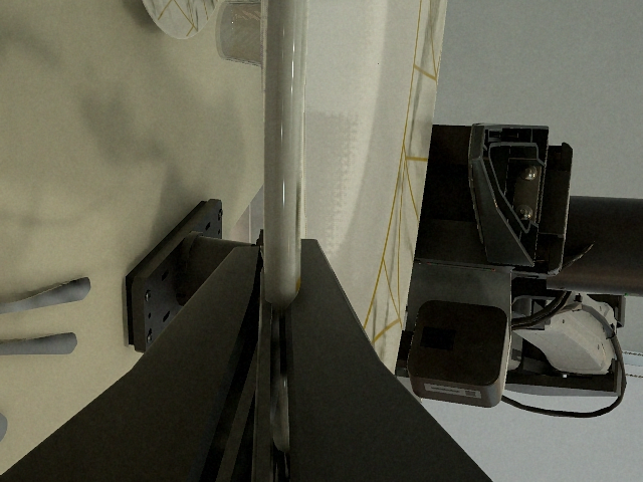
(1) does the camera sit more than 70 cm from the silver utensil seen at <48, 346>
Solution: no
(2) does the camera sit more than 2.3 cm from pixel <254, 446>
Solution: yes
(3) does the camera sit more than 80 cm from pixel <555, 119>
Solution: yes
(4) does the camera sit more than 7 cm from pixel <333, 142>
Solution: yes
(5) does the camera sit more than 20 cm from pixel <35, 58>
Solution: yes
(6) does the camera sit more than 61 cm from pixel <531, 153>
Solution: no
